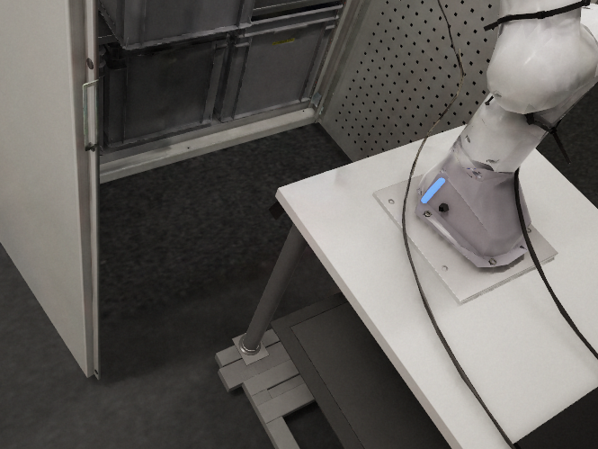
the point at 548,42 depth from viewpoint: 0.80 metres
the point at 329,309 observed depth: 1.46 metres
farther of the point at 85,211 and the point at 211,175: The point at 211,175
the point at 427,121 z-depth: 1.85 metres
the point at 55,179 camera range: 0.96 metres
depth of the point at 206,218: 1.94 metres
